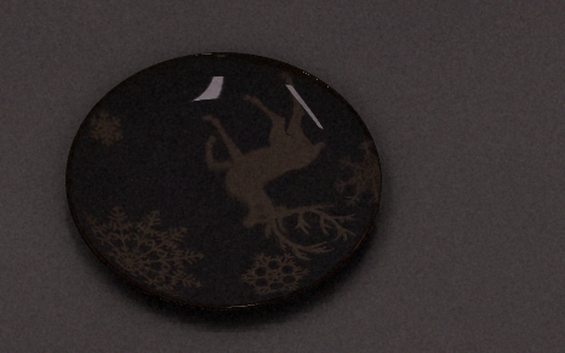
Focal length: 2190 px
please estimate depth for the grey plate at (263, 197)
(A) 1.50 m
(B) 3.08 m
(A) 1.50 m
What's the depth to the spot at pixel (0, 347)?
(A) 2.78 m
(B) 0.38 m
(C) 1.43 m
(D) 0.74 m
(C) 1.43 m
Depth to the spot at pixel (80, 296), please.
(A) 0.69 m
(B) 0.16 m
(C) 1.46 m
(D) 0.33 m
(C) 1.46 m
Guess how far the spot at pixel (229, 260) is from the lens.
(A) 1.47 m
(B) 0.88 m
(A) 1.47 m
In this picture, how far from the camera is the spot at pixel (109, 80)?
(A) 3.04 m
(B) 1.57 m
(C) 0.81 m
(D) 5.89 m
(B) 1.57 m
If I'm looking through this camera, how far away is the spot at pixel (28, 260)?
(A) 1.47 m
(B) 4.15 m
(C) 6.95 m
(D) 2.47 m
(A) 1.47 m
